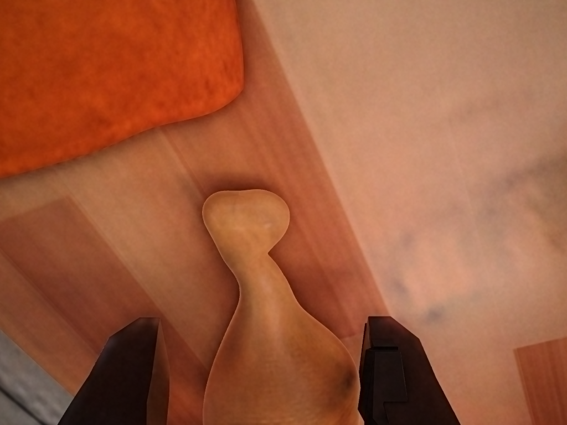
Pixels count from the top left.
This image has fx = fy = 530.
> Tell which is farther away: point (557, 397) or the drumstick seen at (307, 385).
point (557, 397)
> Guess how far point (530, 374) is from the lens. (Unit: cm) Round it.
17 cm
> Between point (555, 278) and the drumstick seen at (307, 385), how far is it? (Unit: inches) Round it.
3 in
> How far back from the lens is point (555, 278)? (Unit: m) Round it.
0.14 m
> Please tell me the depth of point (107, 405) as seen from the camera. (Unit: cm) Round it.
11 cm
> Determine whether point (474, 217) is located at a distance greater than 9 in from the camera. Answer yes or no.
no
